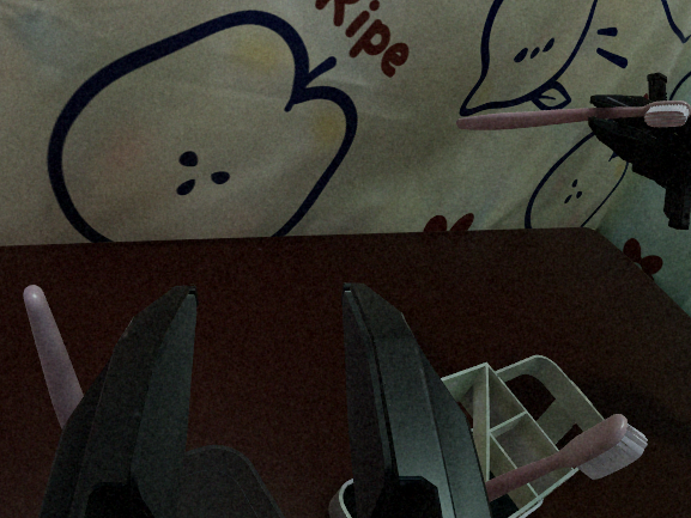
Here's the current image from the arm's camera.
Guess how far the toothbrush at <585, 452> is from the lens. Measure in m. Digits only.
0.13
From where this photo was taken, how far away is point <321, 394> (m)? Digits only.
0.35
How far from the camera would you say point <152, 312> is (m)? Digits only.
0.09
